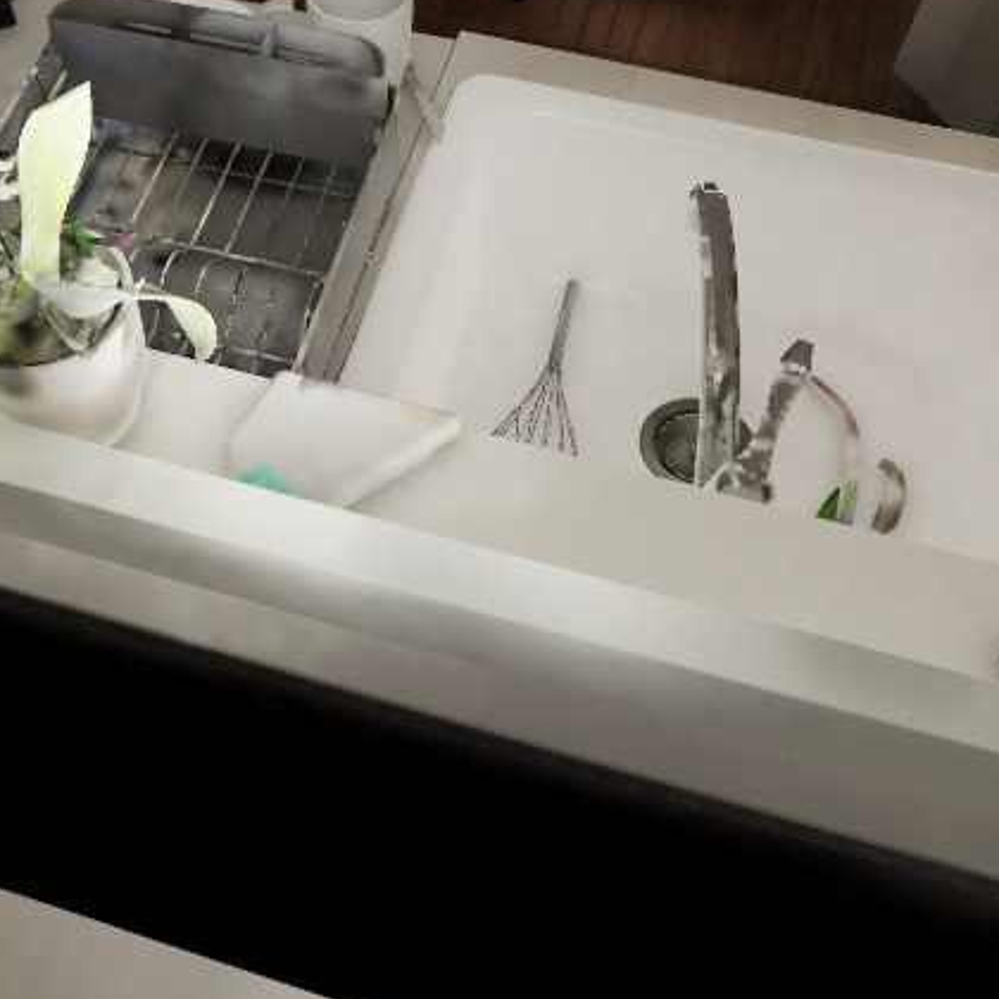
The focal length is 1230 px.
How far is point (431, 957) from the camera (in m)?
1.182
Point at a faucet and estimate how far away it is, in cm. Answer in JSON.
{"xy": [759, 486], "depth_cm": 81.0}
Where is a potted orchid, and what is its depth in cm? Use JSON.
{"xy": [70, 291], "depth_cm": 53.1}
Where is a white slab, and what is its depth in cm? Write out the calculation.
Pixel: (269, 453)
Edge pixels: (242, 421), (416, 466)
Size in pixels = √((416 - 242)² + (466 - 421)²) = 180 px
Real size ≈ 9.8 cm
Distance from the camera = focal length × real size / size in pixels = 1230 × 9.8 / 180 = 67.0 cm
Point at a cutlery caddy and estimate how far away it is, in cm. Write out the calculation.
Pixel: (284, 98)
Edge pixels: (52, 41), (387, 107)
Size in pixels = √((387 - 52)² + (107 - 41)²) = 341 px
Real size ≈ 29.9 cm
Distance from the camera = focal length × real size / size in pixels = 1230 × 29.9 / 341 = 107.9 cm
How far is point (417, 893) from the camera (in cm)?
98.0
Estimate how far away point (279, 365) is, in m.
1.023
